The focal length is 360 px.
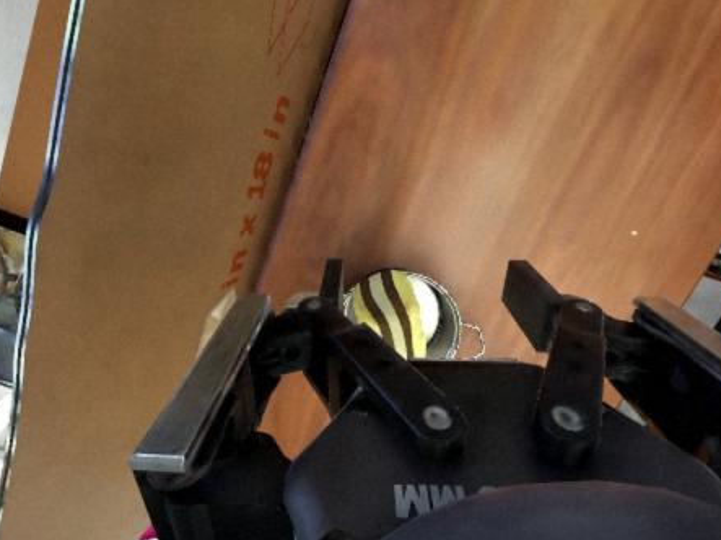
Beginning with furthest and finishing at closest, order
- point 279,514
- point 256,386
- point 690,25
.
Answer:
point 690,25 > point 256,386 > point 279,514

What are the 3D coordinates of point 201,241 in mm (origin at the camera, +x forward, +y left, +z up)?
(228, 101, 18)

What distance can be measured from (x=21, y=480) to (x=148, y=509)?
0.492 feet

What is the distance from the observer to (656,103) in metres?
0.27

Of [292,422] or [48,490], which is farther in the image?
[292,422]

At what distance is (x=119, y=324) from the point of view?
184 mm

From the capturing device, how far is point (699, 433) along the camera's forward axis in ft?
0.32

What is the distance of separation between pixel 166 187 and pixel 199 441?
5.70 inches

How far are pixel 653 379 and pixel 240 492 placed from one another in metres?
0.12

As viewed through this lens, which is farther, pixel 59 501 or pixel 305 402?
pixel 305 402

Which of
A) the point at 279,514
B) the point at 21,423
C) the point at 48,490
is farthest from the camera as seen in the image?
the point at 48,490

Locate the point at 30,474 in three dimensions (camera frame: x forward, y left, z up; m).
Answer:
(0.166, 0.150, -0.092)

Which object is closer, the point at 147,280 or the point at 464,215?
the point at 147,280

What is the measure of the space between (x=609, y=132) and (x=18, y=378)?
376mm

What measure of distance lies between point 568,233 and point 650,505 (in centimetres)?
29.7

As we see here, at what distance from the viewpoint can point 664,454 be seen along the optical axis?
0.243 ft

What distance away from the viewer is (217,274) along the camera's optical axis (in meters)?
0.27

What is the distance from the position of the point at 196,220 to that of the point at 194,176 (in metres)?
0.03

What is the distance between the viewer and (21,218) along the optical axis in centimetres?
40.5

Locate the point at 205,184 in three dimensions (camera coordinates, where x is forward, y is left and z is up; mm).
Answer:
(208, 90, 50)

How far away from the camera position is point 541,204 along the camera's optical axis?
0.29m

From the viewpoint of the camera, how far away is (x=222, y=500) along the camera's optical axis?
0.07 m

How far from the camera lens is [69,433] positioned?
0.593 ft
